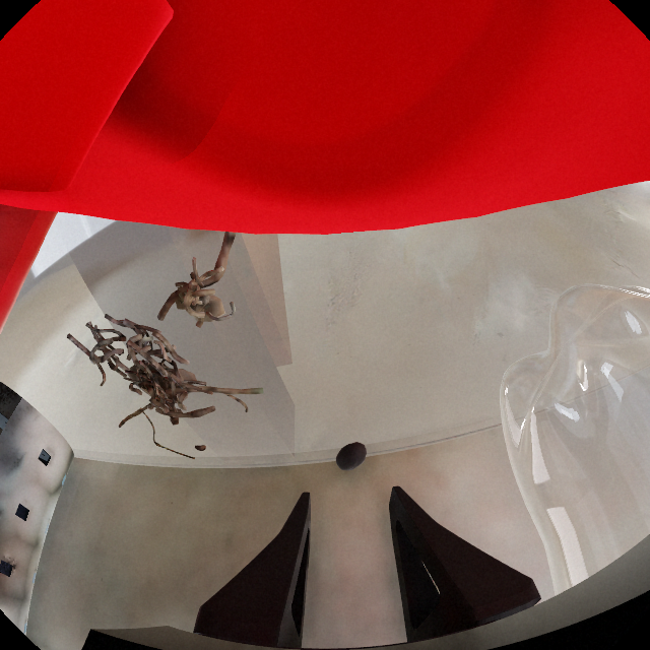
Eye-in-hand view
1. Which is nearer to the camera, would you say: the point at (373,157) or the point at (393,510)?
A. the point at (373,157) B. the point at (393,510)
A
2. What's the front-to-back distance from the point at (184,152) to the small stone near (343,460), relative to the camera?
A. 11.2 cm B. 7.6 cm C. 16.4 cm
B
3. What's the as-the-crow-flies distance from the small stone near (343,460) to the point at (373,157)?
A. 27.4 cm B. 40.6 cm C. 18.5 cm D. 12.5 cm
D
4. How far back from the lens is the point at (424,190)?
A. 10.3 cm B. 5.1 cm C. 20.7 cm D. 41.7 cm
B
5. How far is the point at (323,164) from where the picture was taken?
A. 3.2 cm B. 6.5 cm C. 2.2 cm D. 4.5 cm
B
